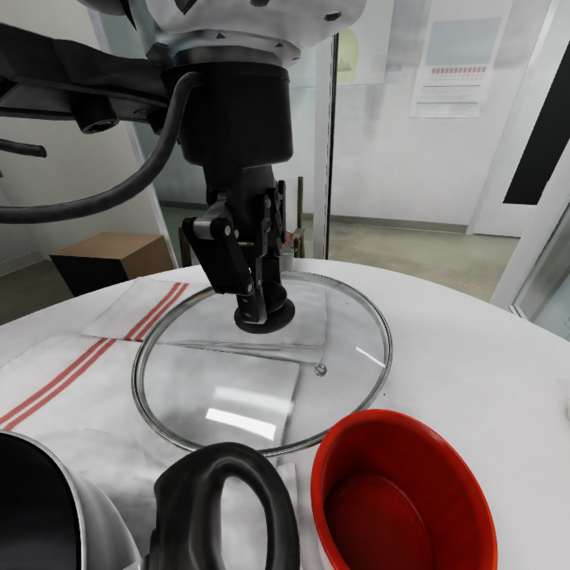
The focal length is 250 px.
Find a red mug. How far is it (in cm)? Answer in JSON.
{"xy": [370, 539], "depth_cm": 17.3}
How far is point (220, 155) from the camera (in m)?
0.14
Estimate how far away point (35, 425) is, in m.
0.23
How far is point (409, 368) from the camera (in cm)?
29.9
